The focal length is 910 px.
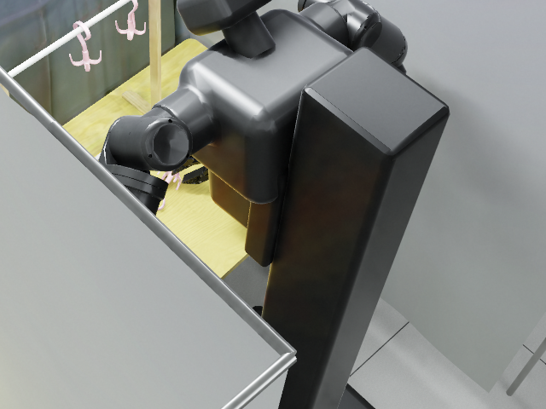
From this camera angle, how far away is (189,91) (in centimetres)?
143.9

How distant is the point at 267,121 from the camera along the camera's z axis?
138.9 cm

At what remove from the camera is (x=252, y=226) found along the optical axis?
64.39 inches

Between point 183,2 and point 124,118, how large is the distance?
208 millimetres

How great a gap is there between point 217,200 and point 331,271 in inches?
10.77

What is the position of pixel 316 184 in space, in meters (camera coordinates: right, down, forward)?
(0.068, -0.032, 1.441)

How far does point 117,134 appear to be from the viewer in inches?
56.44

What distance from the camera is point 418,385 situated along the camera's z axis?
2.83 m

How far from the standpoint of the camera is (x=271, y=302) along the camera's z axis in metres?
1.80

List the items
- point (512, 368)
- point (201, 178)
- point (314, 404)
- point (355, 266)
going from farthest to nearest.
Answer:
point (512, 368) > point (201, 178) > point (314, 404) > point (355, 266)

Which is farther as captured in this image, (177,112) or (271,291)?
(271,291)

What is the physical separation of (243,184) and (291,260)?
21.6 centimetres

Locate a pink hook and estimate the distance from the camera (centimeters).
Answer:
[85, 53], 195.6 centimeters

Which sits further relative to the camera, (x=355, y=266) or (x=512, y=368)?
(x=512, y=368)

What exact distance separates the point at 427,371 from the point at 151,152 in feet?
5.73

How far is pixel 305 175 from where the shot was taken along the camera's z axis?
1.45m

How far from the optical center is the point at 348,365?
6.459ft

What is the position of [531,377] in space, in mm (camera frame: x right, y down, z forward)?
(820, 549, 2892)

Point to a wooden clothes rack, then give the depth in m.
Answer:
(138, 102), 2.404 m
